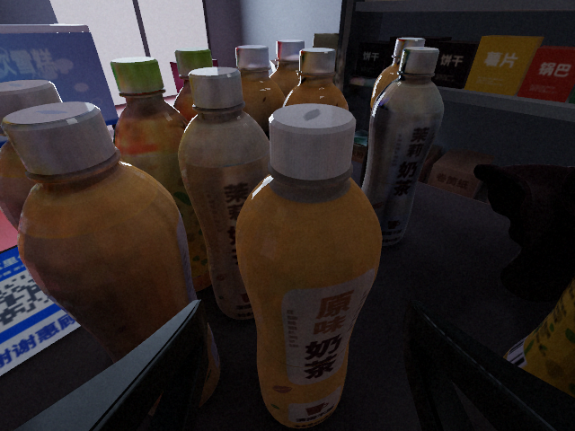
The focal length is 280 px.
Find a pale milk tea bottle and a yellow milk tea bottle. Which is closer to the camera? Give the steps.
Pale milk tea bottle: pixel (404, 127), depth ≈ 26.0 cm
Yellow milk tea bottle: pixel (327, 223), depth ≈ 10.1 cm
Depths: 10.1 < 26.0
Answer: yellow milk tea bottle
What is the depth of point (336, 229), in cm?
10.1
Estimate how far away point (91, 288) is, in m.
0.11
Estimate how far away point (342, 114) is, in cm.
9.9
